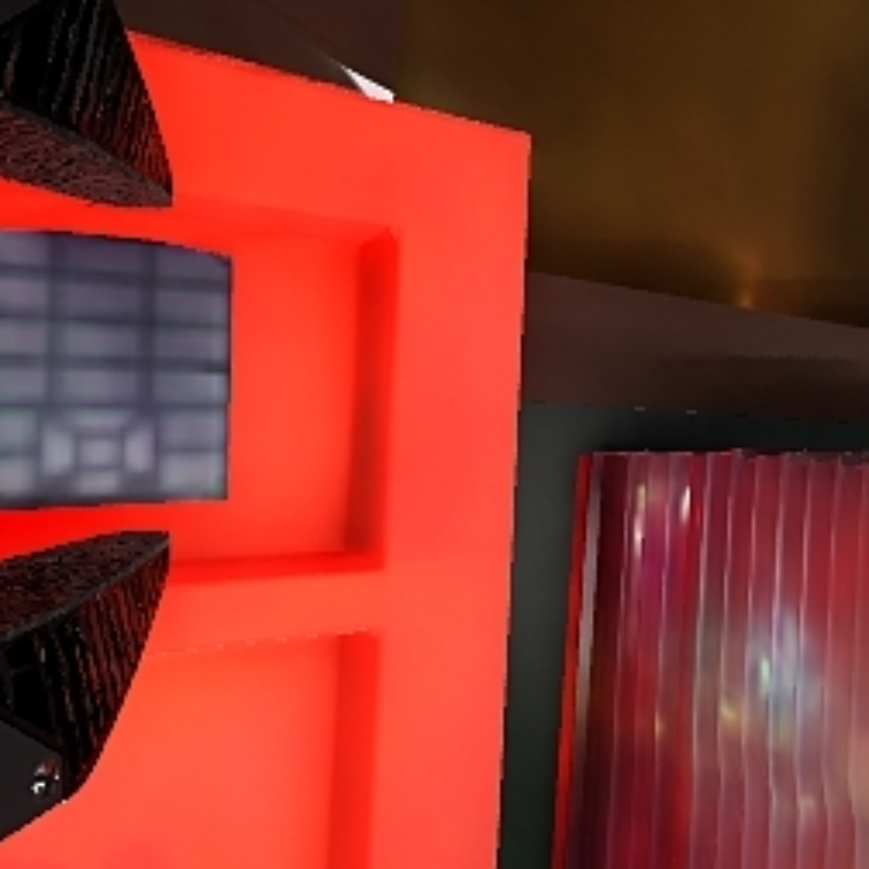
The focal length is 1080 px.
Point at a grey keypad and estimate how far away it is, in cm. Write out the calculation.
Position in the image: (70, 318)
Edges: (89, 234), (89, 506)
Size in the image = 506 - 234 = 272 px
True size ≈ 5.0 cm
Distance = focal length · true size / size in the image = 1080 · 5.0 / 272 = 19.9 cm
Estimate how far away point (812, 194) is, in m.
1.608
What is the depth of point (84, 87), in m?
0.149
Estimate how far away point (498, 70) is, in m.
1.224
